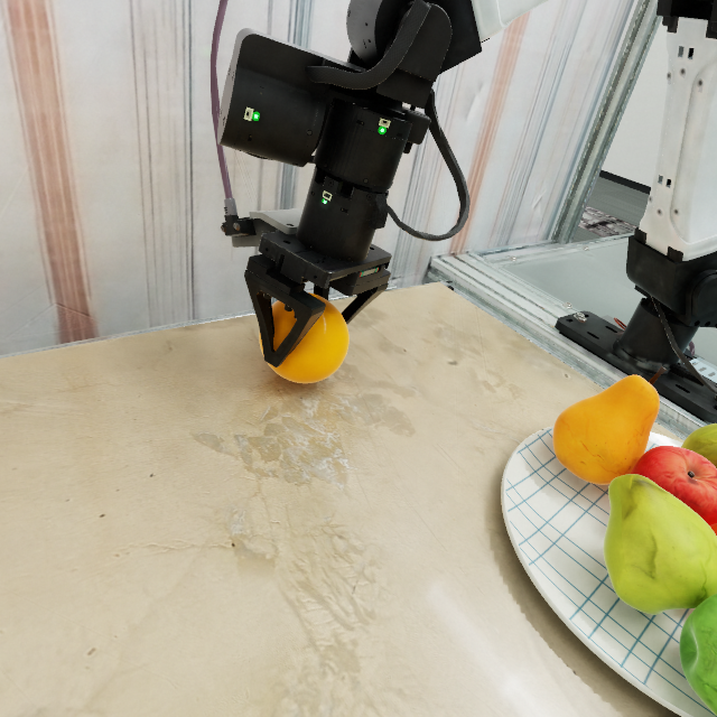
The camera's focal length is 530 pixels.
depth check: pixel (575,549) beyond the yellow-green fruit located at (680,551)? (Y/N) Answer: Y
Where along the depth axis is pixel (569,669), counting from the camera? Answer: approx. 29.4 cm
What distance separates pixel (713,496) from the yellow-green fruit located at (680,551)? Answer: approx. 7.4 cm
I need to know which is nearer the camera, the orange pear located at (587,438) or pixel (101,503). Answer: pixel (101,503)
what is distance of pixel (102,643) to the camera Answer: approx. 26.6 cm
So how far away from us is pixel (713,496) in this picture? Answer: approx. 34.4 cm
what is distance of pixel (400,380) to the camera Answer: approx. 50.2 cm
